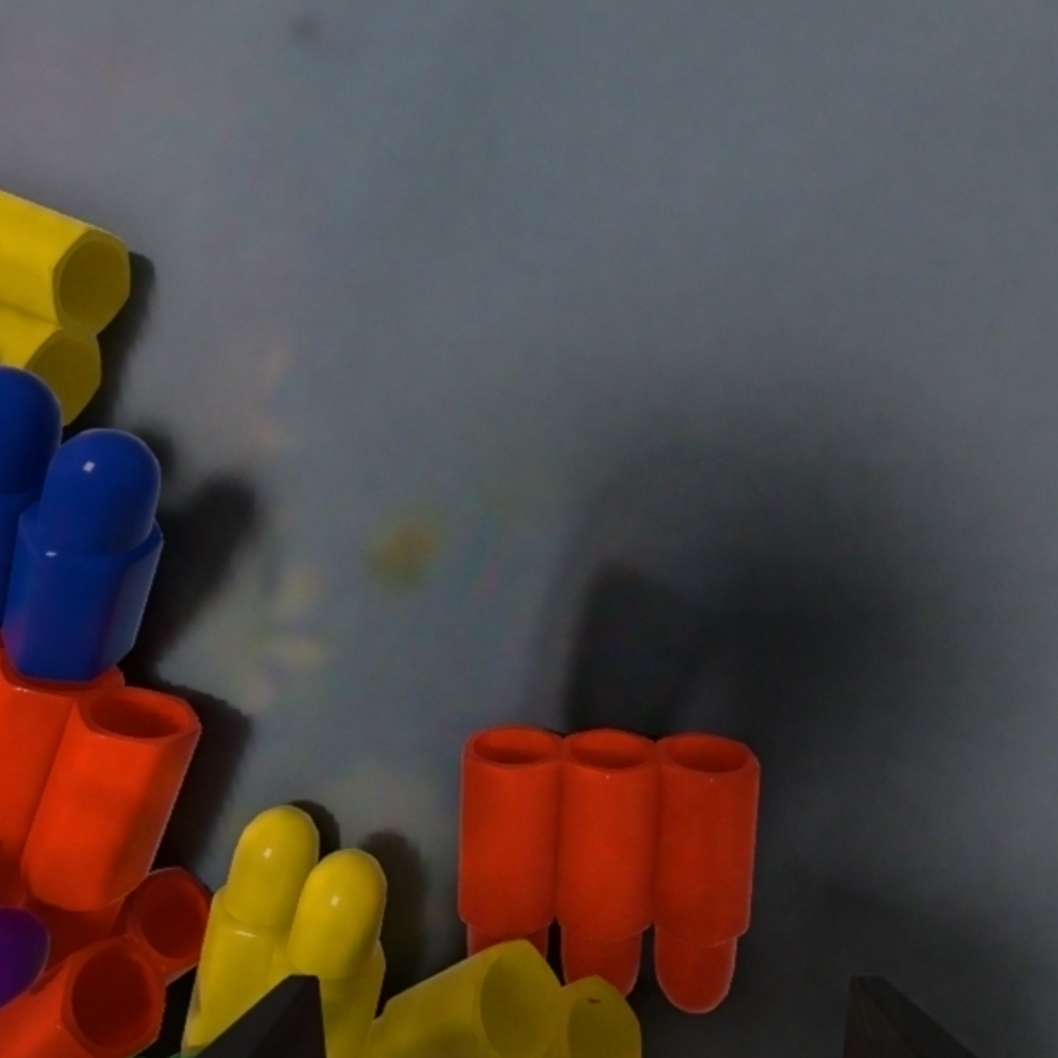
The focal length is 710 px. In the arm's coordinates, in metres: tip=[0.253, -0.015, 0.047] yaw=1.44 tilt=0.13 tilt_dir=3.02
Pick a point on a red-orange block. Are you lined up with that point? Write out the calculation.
Red-orange block: pixel (595, 860)
Going straight down, the gripper lands at: (583, 874)
Offset right in the picture ~ 0.002 m
Offset up in the picture ~ 0.003 m
Picture right, in the arm's axes = (cos(yaw), sin(yaw)) = (cos(1.44), sin(1.44)) = (0.130, 0.991)
Picture up, in the arm's axes = (-sin(yaw), cos(yaw)) = (-0.991, 0.130)
Move = offset right * picture right + offset up * picture up = 0.002 * (0.130, 0.991) + 0.003 * (-0.991, 0.130) = (-0.003, 0.002) m
Goal = tip + move = (0.253, -0.015) + (-0.003, 0.002) = (0.250, -0.013) m
Length of the move = sqrt((-0.003)**2 + 0.002**2) = 0.004 m
Lined up (within 0.02 m)? 0.004 < 0.02, so yes
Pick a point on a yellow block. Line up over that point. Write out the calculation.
Yellow block: pixel (536, 1043)
Going straight down, the gripper lands at: (583, 874)
Offset right in the picture ~ -0.007 m
Offset up in the picture ~ -0.017 m
Picture right, in the arm's axes = (cos(yaw), sin(yaw)) = (cos(1.44), sin(1.44)) = (0.130, 0.991)
Picture up, in the arm's axes = (-sin(yaw), cos(yaw)) = (-0.991, 0.130)
Move = offset right * picture right + offset up * picture up = -0.007 * (0.130, 0.991) + (-0.017) * (-0.991, 0.130) = (0.016, -0.009) m
Goal = tip + move = (0.253, -0.015) + (0.016, -0.009) = (0.269, -0.024) m
Length of the move = sqrt(0.016**2 + (-0.009)**2) = 0.018 m
Lined up before moving (within 0.02 m)? 0.018 < 0.02, so yes
